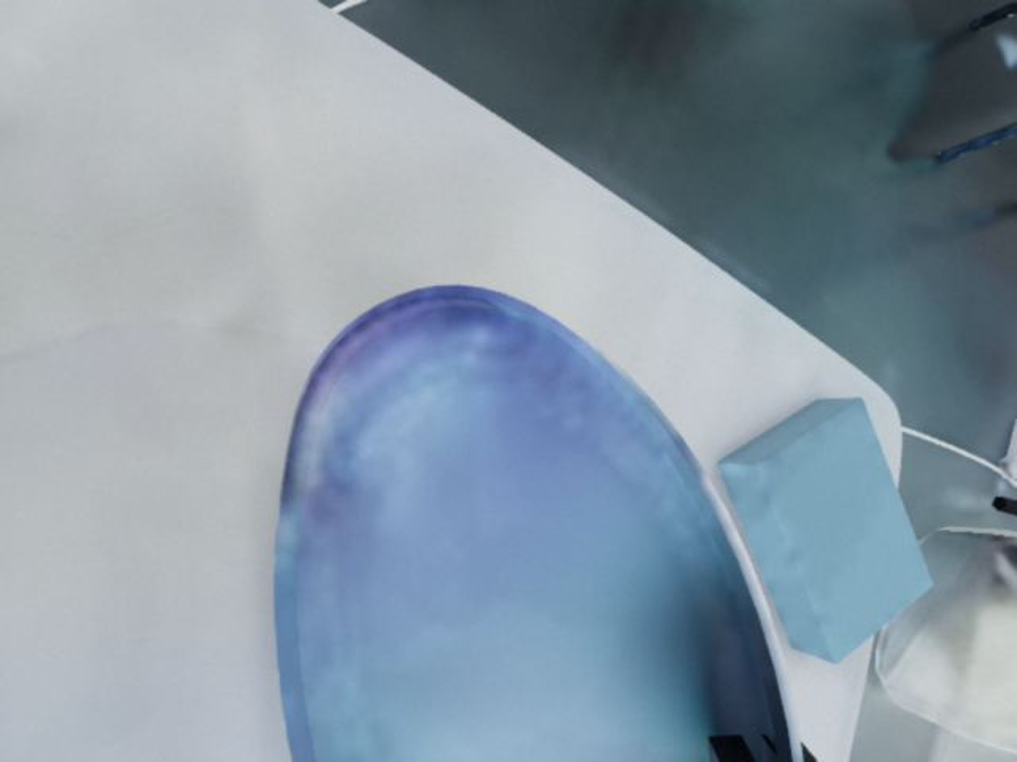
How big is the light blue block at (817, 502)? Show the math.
Real span ≈ 14.2 cm
Edge pixels: (784, 419), (872, 634)
Span in pixels = √((872 - 784)² + (634 - 419)²) = 232 px
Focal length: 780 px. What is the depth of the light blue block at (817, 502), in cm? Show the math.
Distance from the camera = focal length · real span / span in pixels = 780 · 14.2 / 232 = 47.7 cm
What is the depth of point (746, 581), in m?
0.157
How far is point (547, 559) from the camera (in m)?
0.241
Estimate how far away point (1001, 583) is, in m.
1.369
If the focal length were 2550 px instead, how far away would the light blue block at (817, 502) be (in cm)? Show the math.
Distance from the camera = focal length · real span / span in pixels = 2550 · 14.2 / 232 = 156.1 cm
